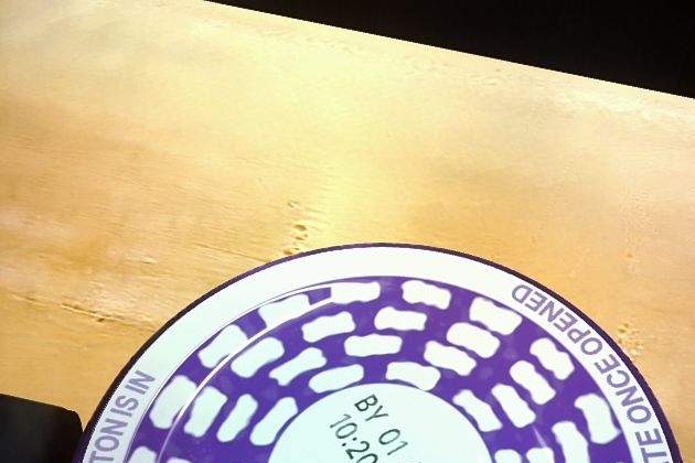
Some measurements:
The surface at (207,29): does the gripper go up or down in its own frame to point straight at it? down
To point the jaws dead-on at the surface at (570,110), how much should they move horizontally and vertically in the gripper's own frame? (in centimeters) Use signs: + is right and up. (5.5, -3.9)
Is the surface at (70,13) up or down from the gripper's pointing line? down
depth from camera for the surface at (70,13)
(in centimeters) 36.0
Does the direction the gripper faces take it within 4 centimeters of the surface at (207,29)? nope
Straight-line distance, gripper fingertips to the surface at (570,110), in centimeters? 24.2
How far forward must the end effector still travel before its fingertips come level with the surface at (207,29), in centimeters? 27.0
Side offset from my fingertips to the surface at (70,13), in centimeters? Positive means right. -13.7
